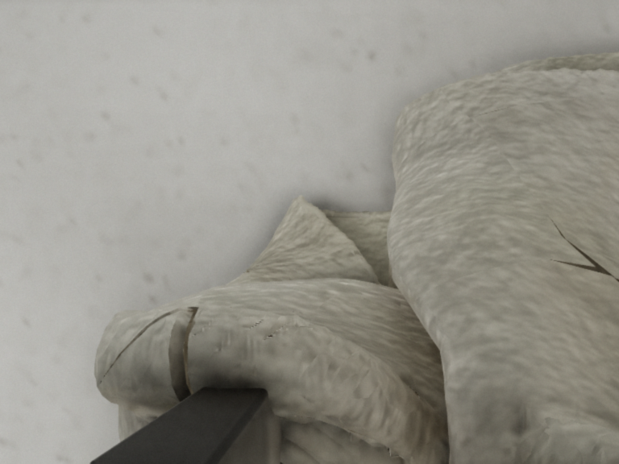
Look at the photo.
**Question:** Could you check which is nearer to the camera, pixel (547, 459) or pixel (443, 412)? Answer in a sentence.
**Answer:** Of pixel (547, 459) and pixel (443, 412), the one in front from the camera's view is pixel (547, 459).

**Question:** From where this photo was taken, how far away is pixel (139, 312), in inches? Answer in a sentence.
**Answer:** Measured from the camera, pixel (139, 312) is 4.4 inches away.

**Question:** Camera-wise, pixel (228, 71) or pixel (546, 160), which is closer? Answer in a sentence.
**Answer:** In the depth comparison of pixel (228, 71) and pixel (546, 160), the closer one is pixel (546, 160).

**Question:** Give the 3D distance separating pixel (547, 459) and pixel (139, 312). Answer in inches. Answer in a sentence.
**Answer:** The estimated distance from pixel (139, 312) to pixel (547, 459) is 2.0 inches.

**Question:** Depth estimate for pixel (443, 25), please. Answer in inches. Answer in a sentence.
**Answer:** In camera coordinates, pixel (443, 25) has a depth of 8.3 inches.

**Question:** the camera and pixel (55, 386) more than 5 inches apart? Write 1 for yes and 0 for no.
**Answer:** 1

